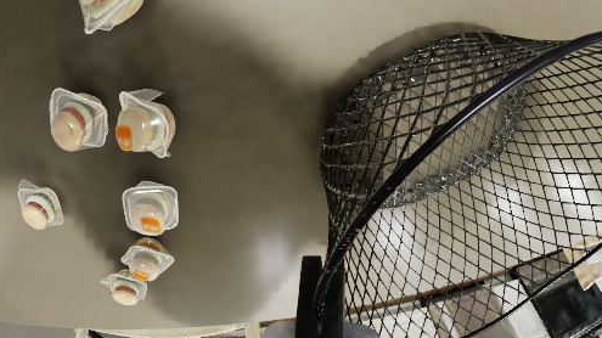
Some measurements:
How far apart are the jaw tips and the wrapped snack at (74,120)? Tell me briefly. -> About 0.147 m straight-line.
